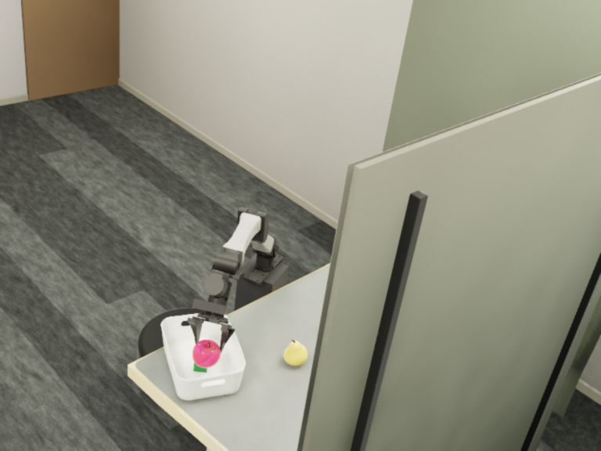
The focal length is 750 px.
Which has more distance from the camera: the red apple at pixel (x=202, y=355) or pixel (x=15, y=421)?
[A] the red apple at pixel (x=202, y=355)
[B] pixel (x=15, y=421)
B
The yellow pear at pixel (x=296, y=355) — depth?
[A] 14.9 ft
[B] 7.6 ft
B
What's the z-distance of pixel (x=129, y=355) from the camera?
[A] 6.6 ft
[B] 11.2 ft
B
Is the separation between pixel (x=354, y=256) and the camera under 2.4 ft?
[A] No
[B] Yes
A
